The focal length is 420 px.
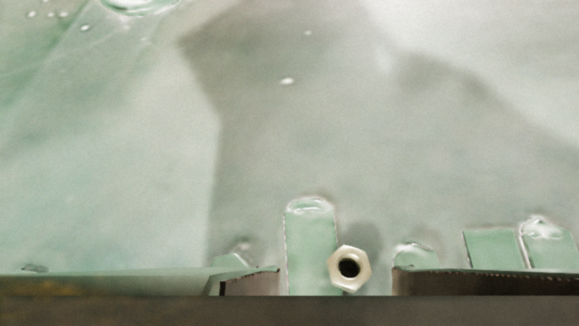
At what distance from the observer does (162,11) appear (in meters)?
0.226

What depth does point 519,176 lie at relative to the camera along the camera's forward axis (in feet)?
0.586

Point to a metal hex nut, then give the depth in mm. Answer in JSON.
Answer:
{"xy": [356, 255], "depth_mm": 155}

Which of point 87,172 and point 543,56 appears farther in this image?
point 543,56

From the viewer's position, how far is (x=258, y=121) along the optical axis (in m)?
0.192

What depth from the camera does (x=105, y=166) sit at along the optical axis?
182 millimetres

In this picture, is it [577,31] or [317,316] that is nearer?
[317,316]

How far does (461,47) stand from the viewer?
213 mm

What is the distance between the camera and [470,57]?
0.210 m

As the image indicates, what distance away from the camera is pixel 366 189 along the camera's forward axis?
0.176 m

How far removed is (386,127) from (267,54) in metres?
0.071

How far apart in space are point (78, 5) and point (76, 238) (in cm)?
13.5

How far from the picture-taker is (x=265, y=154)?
18.4 cm

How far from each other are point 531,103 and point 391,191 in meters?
0.084

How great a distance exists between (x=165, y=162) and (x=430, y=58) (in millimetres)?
139

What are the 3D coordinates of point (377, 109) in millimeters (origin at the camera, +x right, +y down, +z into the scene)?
(41, -25, 195)

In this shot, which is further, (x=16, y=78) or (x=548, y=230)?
(x=16, y=78)

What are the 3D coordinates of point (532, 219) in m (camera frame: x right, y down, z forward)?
(0.098, 0.023, 0.167)
